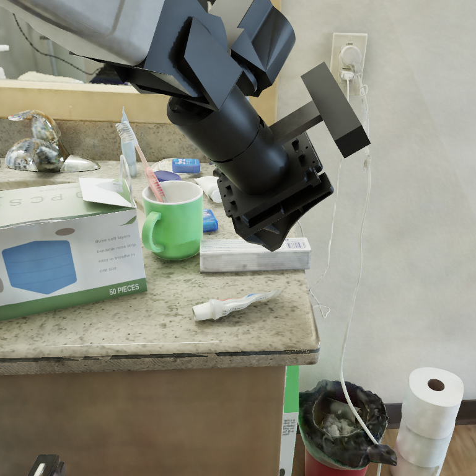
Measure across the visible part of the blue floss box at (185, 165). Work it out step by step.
Actual size ~ 5.1 cm
Endpoints: (172, 165), (200, 165)
Apparent size = 200 - 172 = 28 px
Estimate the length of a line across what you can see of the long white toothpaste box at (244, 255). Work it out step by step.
Actual size ~ 14.2 cm
Endpoints: (199, 257), (311, 253)
Apparent size = sqrt((311 - 199)**2 + (257 - 253)**2) = 112 px
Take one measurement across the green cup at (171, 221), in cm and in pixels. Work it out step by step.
Actual size ~ 11.0 cm
Endpoints: (171, 260), (172, 180)
Apparent size = sqrt((172 - 171)**2 + (260 - 180)**2) = 80 px
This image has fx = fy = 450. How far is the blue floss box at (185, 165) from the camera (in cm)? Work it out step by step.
Distance from the camera = focal length * actual size / apparent size = 450 * 5.1 / 28 = 82.0 cm
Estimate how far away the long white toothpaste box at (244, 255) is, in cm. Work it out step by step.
Distance from the camera = focal length * actual size / apparent size = 450 * 14.2 / 112 = 57.1 cm
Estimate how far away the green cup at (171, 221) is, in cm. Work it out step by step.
Distance from the camera = focal length * actual size / apparent size = 450 * 11.0 / 80 = 61.9 cm
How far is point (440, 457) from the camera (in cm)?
117.0
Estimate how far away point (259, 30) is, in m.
0.35
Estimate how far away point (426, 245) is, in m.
1.12
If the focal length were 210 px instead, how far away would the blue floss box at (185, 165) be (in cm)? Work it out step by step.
Distance from the camera = focal length * actual size / apparent size = 210 * 5.1 / 28 = 38.2 cm
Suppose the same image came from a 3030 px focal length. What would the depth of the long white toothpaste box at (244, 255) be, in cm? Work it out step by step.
Distance from the camera = focal length * actual size / apparent size = 3030 * 14.2 / 112 = 384.2 cm
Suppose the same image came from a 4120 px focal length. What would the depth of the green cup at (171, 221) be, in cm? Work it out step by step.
Distance from the camera = focal length * actual size / apparent size = 4120 * 11.0 / 80 = 566.5 cm
